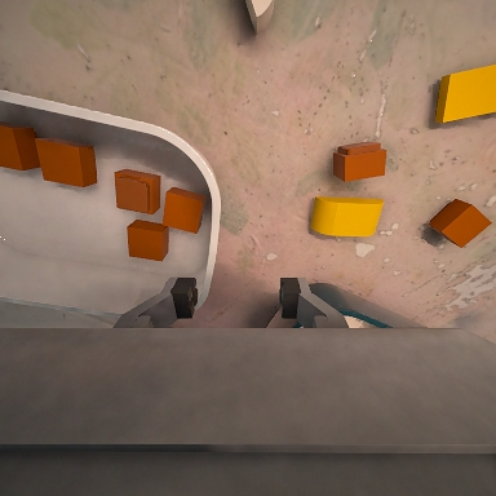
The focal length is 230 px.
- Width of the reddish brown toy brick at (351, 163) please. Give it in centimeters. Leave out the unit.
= 2.8
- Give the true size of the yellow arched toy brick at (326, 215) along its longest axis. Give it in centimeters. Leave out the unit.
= 6.0
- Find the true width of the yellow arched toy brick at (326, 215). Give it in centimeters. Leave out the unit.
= 3.5
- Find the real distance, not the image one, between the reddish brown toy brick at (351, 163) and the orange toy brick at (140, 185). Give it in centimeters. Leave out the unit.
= 17.2
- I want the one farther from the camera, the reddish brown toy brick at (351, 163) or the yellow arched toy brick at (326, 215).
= yellow arched toy brick
